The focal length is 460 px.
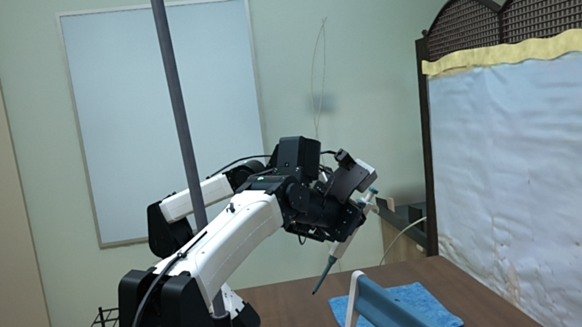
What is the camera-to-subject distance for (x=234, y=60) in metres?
2.333

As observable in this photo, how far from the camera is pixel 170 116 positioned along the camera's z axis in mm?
2324

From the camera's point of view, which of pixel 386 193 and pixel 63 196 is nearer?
pixel 63 196

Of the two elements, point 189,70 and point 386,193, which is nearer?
point 189,70

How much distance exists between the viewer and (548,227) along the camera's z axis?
1.117m

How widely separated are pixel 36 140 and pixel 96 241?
0.584 m

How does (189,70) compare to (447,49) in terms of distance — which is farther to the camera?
(189,70)

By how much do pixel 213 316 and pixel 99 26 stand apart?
1.917 m

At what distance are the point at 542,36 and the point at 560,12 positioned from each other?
0.225 ft

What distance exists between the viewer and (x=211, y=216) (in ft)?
7.930

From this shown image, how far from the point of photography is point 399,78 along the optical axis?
2475 millimetres

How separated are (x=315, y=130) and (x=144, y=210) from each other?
984mm

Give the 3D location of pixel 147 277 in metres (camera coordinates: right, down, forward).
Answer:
(-0.151, 0.120, 0.482)

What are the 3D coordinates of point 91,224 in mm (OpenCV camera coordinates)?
(-1023, 313, 2349)

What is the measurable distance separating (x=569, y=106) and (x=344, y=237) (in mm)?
633

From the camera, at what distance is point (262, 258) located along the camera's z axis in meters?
2.496

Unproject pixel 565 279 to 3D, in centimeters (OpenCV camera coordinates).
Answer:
(64.6, 27.3, 107.8)

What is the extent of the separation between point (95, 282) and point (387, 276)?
159.5cm

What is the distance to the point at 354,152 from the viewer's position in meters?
2.493

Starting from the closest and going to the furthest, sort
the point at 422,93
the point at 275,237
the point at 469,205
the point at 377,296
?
the point at 377,296 < the point at 469,205 < the point at 422,93 < the point at 275,237

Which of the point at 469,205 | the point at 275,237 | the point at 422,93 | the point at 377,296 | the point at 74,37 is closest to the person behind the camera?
the point at 377,296

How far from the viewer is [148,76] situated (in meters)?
2.286

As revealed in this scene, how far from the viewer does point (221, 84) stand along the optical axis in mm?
2339
